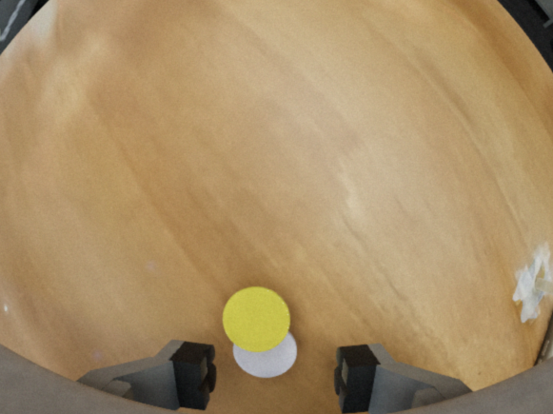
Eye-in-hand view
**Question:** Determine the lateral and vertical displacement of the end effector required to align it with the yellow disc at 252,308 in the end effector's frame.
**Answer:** left 1.1 centimeters, up 1.1 centimeters

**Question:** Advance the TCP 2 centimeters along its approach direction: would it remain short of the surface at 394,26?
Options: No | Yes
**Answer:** Yes

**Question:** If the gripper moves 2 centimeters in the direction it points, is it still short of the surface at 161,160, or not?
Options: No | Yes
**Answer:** Yes

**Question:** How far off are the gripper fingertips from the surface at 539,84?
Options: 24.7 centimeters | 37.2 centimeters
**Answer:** 24.7 centimeters

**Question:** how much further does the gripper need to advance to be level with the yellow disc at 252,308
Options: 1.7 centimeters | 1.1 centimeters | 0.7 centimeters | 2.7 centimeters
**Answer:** 2.7 centimeters

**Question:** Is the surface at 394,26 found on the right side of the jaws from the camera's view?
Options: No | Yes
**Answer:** Yes

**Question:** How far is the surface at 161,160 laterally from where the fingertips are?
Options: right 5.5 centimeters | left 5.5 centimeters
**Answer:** left 5.5 centimeters

